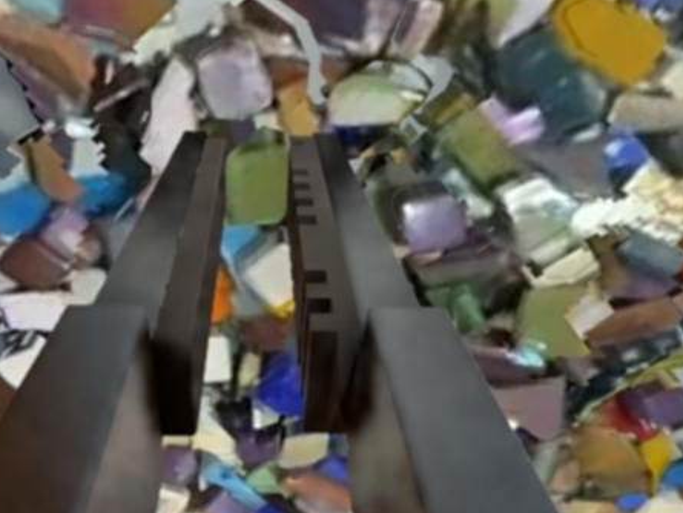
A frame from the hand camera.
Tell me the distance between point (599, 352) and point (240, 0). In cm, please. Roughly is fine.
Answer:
10 cm.
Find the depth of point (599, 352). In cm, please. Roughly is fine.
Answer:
12 cm.
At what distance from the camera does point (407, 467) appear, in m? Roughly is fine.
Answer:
0.03 m.
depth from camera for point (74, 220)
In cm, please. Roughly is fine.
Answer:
9 cm.
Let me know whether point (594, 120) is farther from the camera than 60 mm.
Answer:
Yes.
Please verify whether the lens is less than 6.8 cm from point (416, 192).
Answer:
No.
